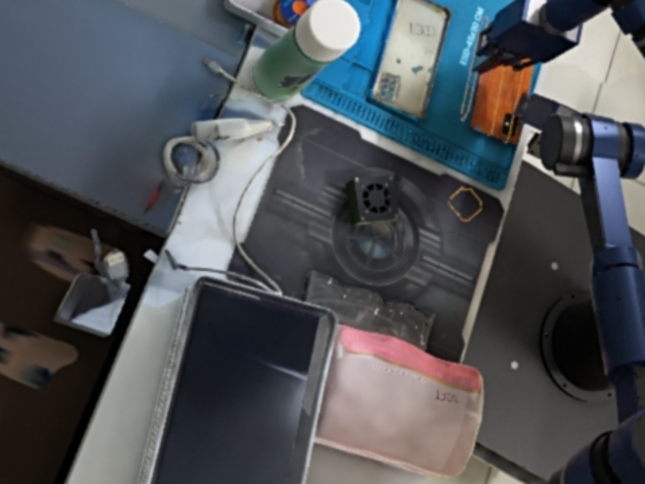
> From this vantage point, how far off is the phone case at (418, 54)? Reply in plain English.
Roughly 1.70m.
> please estimate depth for the pink package at (406, 386)
Reply in plain English.
Depth: 1.50m.
> Determine whether the black-screened rectangular slab at (301, 453) is positioned at a distance of less than 0.6m from the camera. Yes or no?
No.
> Checking: how far is the cable at (205, 62) from my camera right now? Reply in plain English.
About 1.59m from the camera.
> Depth estimate for the blue-grey mat at (93, 77), please. Reply in plain English.
Its depth is about 1.54m.
> Along the viewing direction, how far away is the surface at (43, 463)? Reply in plain English.
Maybe 1.49m.
